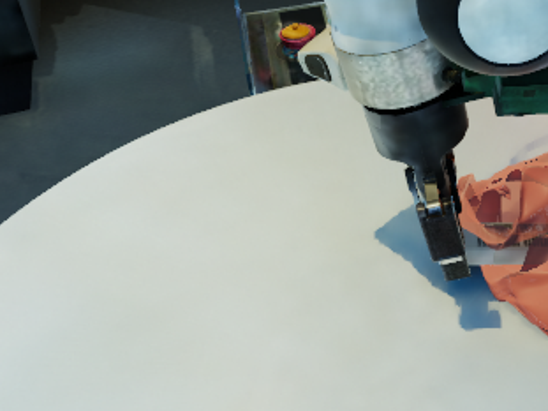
quick q: the point at column 266, row 74 under 300cm from the cam?
yes
Could you work out the distance between the point at column 207, row 344 and the point at column 88, row 348 (centimetres)? No need to be exact. Digits only.
10
The point at column 88, row 348 vs the point at column 436, row 11: is the first one nearer the camera?
no
Estimate depth: the point at column 281, row 134. Report lengths in centimetres. No need to be exact. Digits only.
102
So how far is the point at column 436, row 11 from the point at column 499, row 20 (centimetres)? No need to be exact. Digits only.
4
Measure the point at column 281, row 134 to the point at column 490, row 325, straight line. Report lengths in centimetres. No need to be exact. Digits only.
35
The point at column 499, row 20 is how far from the camera (centimetres)? No need to be exact. Digits only.
51
